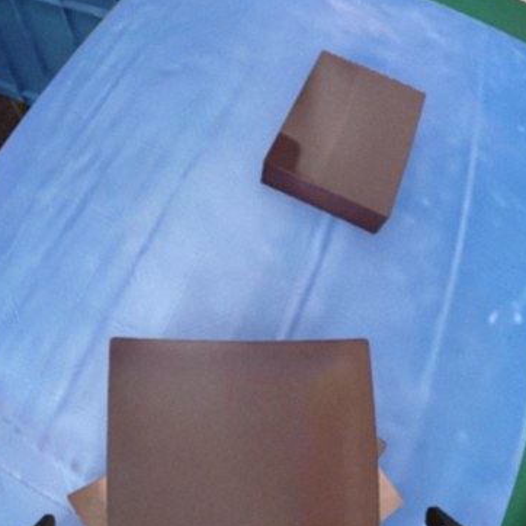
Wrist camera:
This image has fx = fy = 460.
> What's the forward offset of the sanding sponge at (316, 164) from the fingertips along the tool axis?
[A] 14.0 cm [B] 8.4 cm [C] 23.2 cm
[A] 14.0 cm
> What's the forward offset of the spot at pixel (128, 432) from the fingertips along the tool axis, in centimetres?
0.6 cm
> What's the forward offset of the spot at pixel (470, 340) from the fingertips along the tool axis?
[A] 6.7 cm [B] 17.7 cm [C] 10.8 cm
[C] 10.8 cm
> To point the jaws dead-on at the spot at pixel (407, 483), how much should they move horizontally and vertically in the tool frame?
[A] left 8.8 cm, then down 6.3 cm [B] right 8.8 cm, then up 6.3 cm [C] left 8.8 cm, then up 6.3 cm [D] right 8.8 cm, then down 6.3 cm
[D] right 8.8 cm, then down 6.3 cm
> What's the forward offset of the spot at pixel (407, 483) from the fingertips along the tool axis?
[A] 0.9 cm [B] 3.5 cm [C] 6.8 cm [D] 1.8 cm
[C] 6.8 cm
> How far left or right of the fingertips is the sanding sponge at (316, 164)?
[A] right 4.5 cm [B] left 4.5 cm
[A] right 4.5 cm
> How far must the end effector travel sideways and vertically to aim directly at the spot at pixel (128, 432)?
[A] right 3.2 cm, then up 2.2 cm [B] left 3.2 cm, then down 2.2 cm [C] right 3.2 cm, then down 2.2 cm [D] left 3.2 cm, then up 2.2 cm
[D] left 3.2 cm, then up 2.2 cm
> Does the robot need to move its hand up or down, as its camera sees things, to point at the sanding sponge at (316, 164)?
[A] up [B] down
[A] up
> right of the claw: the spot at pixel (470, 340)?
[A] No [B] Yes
[B] Yes
